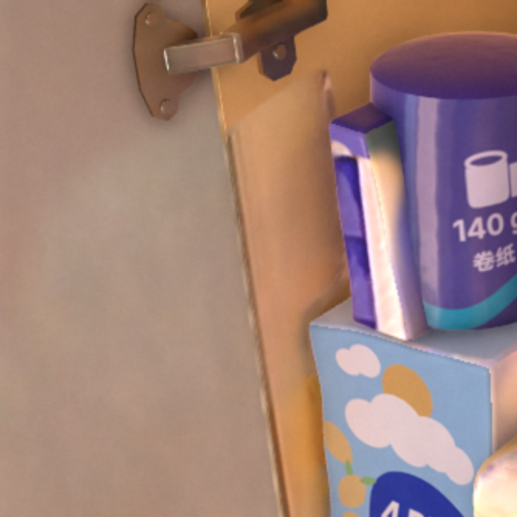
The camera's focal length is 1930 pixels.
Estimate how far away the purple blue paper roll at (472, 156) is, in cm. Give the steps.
Actual size ~ 15.7 cm
Endpoints: (472, 30), (472, 330)
Apparent size = 330 - 30 = 300 px
Depth = focal length * actual size / apparent size = 1930 * 15.7 / 300 = 101.0 cm
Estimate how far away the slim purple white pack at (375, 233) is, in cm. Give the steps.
Actual size ~ 12.0 cm
Endpoints: (354, 109), (394, 337)
Apparent size = sqrt((394 - 354)**2 + (337 - 109)**2) = 231 px
Depth = focal length * actual size / apparent size = 1930 * 12.0 / 231 = 100.3 cm
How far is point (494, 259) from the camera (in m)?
0.983
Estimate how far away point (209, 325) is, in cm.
100.3
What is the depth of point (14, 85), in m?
0.889
